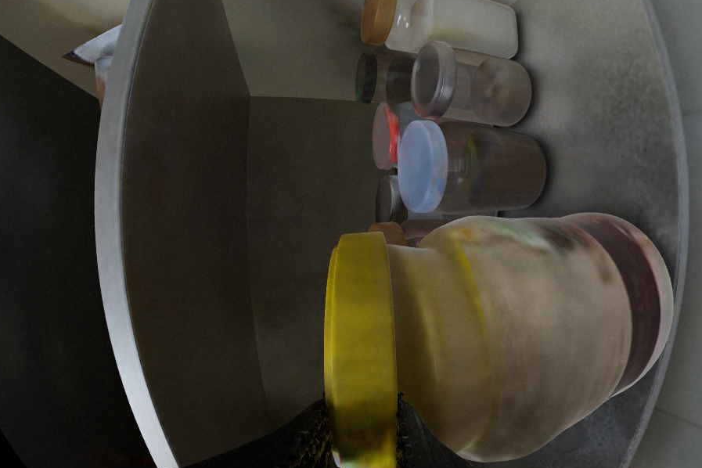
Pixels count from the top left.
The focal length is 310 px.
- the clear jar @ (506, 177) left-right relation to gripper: right
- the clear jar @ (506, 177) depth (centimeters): 22
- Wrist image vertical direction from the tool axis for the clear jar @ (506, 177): up
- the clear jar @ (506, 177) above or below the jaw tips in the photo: above
